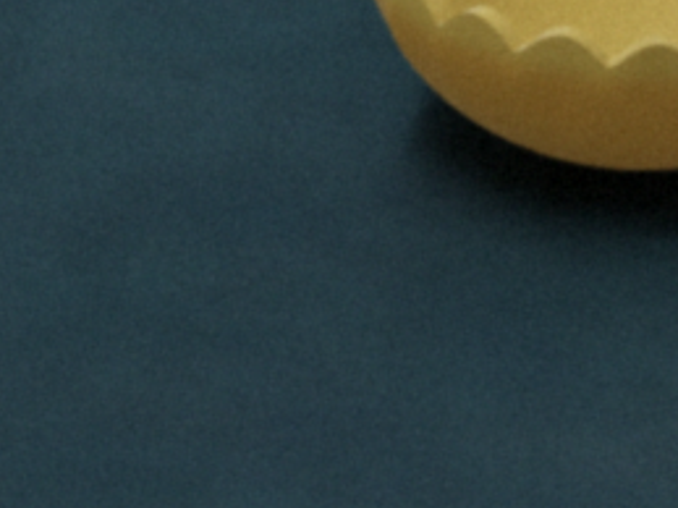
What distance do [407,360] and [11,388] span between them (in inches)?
1.30

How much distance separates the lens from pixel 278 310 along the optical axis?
514 millimetres

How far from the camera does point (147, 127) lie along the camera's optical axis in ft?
1.793

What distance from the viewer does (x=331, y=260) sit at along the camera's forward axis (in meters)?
0.523

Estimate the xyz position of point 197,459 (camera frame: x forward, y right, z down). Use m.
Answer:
(0.490, -0.011, 0.016)

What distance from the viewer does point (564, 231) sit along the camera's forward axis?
53.0cm

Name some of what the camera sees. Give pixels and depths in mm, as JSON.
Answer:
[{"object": "yellow small bowl", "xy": [548, 37], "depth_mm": 520}]

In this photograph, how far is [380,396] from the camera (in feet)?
1.643

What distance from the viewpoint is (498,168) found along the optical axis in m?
0.541

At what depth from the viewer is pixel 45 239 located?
52.5 cm

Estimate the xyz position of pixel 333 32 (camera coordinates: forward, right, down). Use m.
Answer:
(0.567, 0.000, -0.020)

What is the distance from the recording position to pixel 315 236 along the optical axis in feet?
1.730
